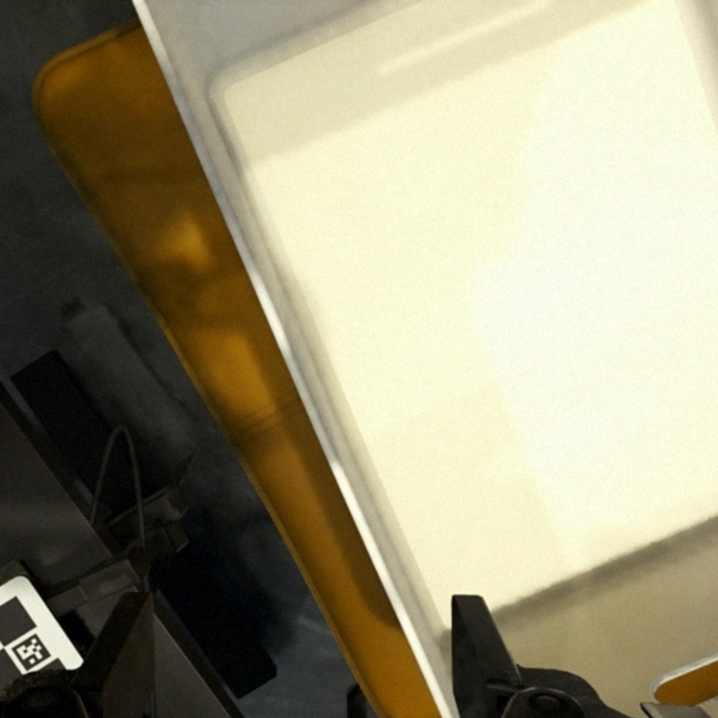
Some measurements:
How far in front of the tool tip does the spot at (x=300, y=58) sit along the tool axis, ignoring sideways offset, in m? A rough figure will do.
0.28 metres
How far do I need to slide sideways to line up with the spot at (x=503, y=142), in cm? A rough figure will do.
Right by 10 centimetres
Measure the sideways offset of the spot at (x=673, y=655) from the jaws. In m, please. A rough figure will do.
Right by 0.18 metres
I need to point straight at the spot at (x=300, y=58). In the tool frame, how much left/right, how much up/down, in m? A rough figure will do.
Left by 0.01 metres and up by 0.18 metres
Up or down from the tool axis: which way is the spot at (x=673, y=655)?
Down
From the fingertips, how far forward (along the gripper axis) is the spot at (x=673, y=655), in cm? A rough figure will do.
19 centimetres
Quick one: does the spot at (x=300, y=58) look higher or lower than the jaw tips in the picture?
Higher
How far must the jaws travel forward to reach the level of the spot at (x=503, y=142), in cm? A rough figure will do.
28 centimetres
